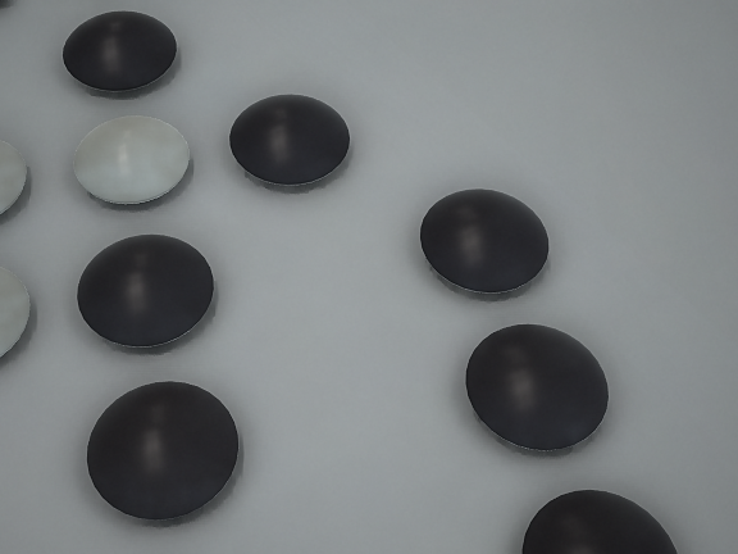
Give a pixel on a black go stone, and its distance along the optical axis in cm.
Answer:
[183,457], 11.4 cm

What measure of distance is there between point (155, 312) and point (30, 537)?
3.2 cm

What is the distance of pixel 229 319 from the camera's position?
5.21 inches

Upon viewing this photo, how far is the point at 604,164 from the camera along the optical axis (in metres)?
0.152

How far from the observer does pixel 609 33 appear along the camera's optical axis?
17.0 centimetres

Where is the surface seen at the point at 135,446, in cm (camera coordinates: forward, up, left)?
(11.4, -2.0, 2.8)

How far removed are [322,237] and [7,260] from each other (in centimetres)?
4.5

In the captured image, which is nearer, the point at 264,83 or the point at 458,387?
the point at 458,387

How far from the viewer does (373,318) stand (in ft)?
0.439

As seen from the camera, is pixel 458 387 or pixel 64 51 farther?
pixel 64 51

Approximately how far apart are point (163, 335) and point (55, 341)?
0.015 m

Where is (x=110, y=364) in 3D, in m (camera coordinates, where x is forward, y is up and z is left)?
(0.127, -0.012, 0.034)

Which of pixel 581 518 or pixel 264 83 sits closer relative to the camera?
pixel 581 518

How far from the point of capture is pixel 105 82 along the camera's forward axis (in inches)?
6.02

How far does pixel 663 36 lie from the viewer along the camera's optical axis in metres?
0.170

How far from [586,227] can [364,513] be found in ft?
0.182

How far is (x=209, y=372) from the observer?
0.418ft

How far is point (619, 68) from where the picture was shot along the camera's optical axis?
165 millimetres
